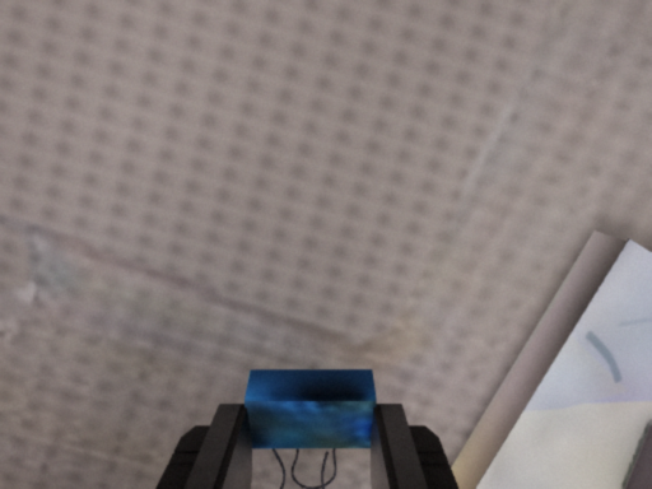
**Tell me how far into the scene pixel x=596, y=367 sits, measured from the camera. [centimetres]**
19 cm.

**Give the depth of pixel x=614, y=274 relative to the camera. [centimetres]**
19 cm.

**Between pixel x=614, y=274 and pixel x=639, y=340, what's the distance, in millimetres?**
25 mm.

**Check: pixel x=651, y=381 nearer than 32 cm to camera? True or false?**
True.

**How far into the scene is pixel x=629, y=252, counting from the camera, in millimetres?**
186 mm.

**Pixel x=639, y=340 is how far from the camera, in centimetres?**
19 cm.

